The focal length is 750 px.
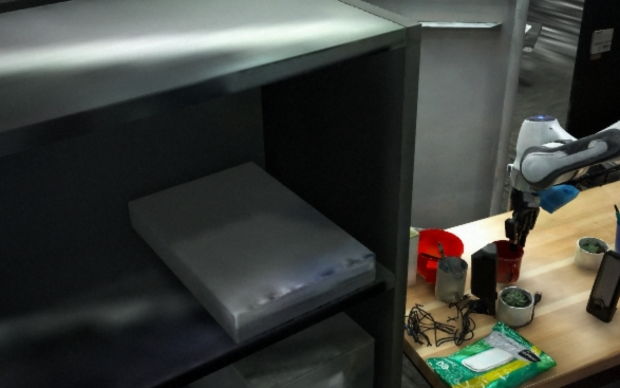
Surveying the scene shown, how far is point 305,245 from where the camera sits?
1128mm

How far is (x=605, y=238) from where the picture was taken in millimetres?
2070

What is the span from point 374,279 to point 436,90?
2.034 meters

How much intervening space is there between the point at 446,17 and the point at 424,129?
485 mm

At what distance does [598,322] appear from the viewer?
5.806 feet

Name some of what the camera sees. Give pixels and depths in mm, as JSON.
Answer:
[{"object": "green packet", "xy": [504, 365], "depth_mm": 1604}, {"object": "black speaker", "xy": [611, 262], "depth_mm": 1724}, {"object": "rectangular box", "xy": [281, 245], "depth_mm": 1129}]

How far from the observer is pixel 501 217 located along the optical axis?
7.118 ft

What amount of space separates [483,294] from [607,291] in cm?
28.5

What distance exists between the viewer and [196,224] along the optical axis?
1184 millimetres

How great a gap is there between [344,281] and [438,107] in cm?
210.0

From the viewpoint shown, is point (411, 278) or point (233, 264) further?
point (411, 278)

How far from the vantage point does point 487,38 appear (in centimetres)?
289.3

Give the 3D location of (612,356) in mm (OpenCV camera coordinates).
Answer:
(675, 363, 1677)

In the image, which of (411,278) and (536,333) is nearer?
(536,333)

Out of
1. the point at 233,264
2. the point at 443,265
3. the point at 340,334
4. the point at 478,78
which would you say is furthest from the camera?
the point at 478,78

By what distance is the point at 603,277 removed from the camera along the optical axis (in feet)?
5.733

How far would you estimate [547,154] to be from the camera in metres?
1.646

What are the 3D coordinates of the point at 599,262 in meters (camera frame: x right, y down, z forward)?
(0.743, 0.176, 1.927)
